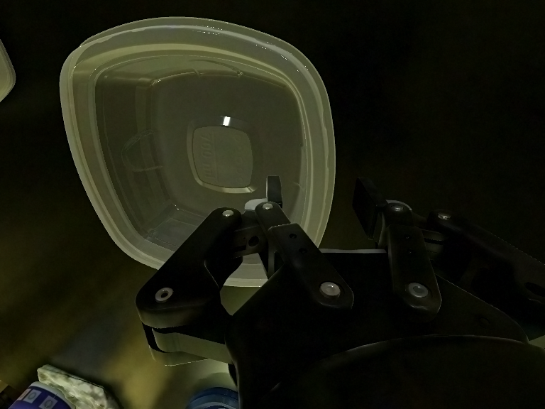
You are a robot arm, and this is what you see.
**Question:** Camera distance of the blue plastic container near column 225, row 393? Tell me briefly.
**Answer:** The depth of the blue plastic container near column 225, row 393 is 39.4 cm.

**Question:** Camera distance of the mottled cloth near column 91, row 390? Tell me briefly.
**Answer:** The depth of the mottled cloth near column 91, row 390 is 49.7 cm.

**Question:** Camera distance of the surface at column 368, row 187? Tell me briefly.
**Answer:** The depth of the surface at column 368, row 187 is 15.2 cm.

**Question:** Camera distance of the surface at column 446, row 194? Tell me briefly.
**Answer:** The depth of the surface at column 446, row 194 is 19.5 cm.

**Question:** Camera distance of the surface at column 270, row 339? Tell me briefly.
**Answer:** The depth of the surface at column 270, row 339 is 7.0 cm.

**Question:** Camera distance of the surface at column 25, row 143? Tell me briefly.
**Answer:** The depth of the surface at column 25, row 143 is 26.5 cm.

